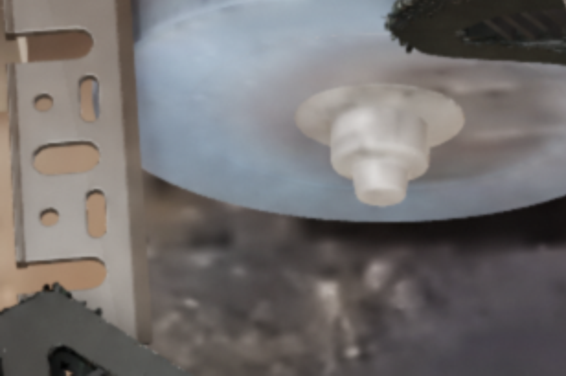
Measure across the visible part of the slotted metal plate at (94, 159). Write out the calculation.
Actual size ≈ 2.9 cm
Endpoints: (11, 165), (141, 157)
Size in the image = √((141 - 11)² + (165 - 157)²) = 130 px
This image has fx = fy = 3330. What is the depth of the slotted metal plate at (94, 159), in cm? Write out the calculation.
Depth = focal length · actual size / size in the image = 3330 · 2.9 / 130 = 74.3 cm
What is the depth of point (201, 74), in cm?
79.1
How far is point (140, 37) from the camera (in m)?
0.774
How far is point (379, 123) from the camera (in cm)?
80.3
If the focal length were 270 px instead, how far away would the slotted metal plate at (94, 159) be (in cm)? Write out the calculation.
Depth = focal length · actual size / size in the image = 270 · 2.9 / 130 = 6.0 cm
